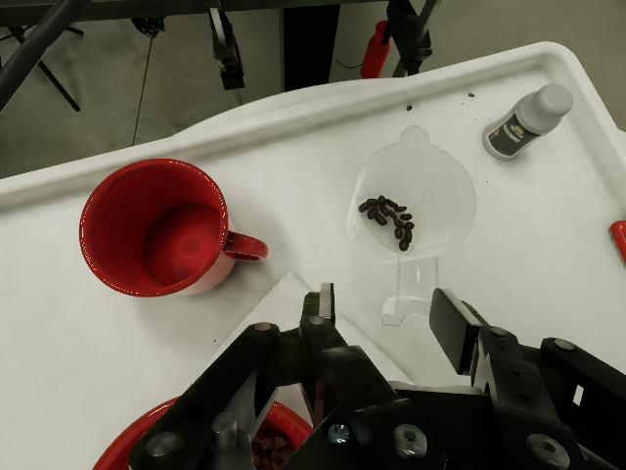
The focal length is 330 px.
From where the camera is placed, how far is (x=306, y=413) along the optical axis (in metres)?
0.26

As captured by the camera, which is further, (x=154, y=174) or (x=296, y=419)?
(x=154, y=174)

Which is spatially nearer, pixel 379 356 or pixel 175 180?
pixel 175 180

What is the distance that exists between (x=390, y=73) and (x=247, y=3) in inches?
41.25

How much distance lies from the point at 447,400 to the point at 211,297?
8.84 inches

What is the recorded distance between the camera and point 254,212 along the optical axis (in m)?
0.29

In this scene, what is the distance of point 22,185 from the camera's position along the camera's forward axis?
25.9 cm

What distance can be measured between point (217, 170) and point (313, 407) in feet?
0.79

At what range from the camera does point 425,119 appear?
32.7cm

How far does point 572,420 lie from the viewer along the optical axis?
99mm

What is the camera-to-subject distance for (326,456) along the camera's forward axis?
0.222 feet

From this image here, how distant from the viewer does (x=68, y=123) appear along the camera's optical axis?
1068 mm

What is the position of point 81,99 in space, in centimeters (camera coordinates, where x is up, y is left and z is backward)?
(45.2, 77.2, -109.1)

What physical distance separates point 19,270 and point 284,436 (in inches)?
9.90

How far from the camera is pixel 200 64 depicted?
1152mm

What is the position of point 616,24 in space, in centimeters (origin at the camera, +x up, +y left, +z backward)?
(85.2, -123.3, -132.7)

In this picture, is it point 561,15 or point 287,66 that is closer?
point 287,66

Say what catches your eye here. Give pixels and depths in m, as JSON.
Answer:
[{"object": "small gray container", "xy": [503, 141], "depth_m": 0.304}, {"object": "clear plastic measuring cup", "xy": [446, 200], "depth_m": 0.248}, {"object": "red mug", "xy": [186, 253], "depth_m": 0.279}]
